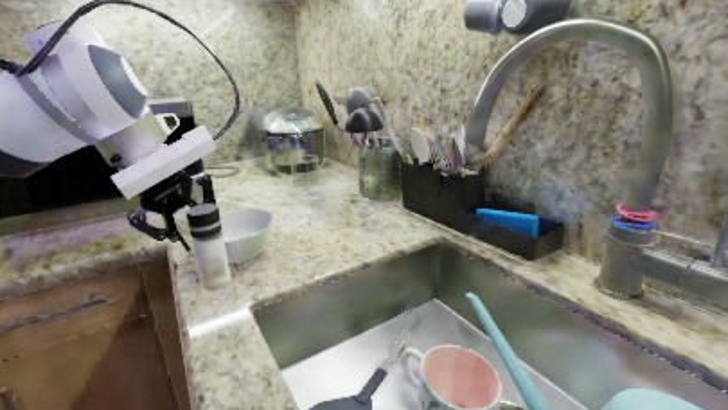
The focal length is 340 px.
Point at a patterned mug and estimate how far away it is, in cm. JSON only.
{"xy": [452, 380], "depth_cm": 49.5}
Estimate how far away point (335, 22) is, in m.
1.06
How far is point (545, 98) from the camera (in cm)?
55.2
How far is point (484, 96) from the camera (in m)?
0.45
